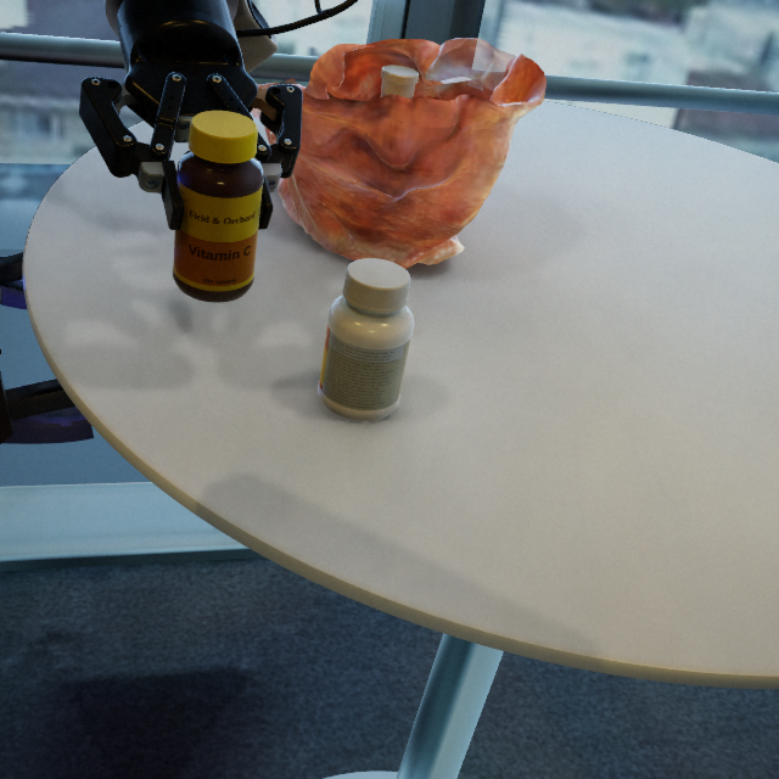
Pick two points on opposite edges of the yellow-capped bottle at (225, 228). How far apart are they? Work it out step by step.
True span ≈ 4.5 cm
Opposite edges: (181, 224), (258, 232)
Apparent span = sqrt((258 - 181)^2 + (232 - 224)^2) = 77 px
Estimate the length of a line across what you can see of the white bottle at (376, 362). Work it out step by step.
True span ≈ 5.2 cm
Opposite edges: (323, 353), (405, 367)
Apparent span = sqrt((405 - 323)^2 + (367 - 353)^2) = 83 px
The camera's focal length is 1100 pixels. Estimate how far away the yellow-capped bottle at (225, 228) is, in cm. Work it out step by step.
Depth = focal length * true span / apparent span = 1100 * 4.5 / 77 = 64.3 cm
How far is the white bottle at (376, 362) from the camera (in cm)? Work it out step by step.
Depth = focal length * true span / apparent span = 1100 * 5.2 / 83 = 68.9 cm
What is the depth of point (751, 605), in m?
0.615
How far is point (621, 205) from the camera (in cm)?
108.4
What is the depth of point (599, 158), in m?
1.186
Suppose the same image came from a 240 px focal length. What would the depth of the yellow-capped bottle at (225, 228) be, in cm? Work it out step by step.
Depth = focal length * true span / apparent span = 240 * 4.5 / 77 = 14.0 cm
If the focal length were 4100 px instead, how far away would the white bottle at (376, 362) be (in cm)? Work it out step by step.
Depth = focal length * true span / apparent span = 4100 * 5.2 / 83 = 256.9 cm
